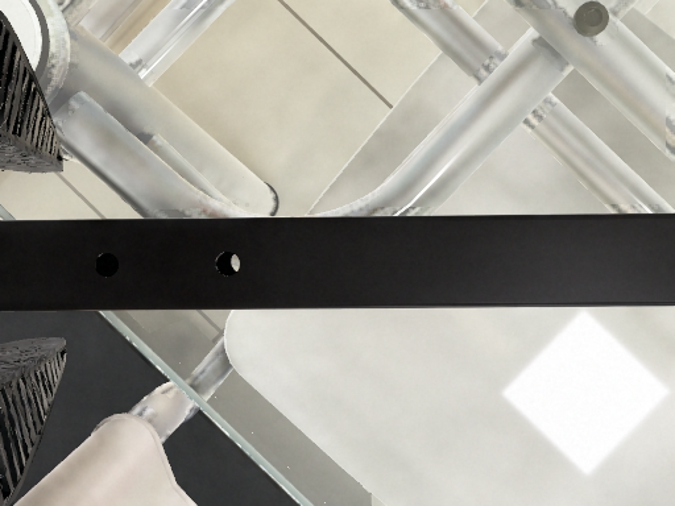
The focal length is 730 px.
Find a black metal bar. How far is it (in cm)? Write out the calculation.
Location: (124, 260)
Opposite edges: (337, 216), (337, 309)
Apparent size = 309 - 216 = 93 px
Actual size: about 2.5 cm
Depth = focal length * actual size / apparent size = 730 * 2.5 / 93 = 19.6 cm
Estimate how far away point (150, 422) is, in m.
0.329
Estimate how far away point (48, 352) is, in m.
0.173
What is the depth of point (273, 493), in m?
0.692
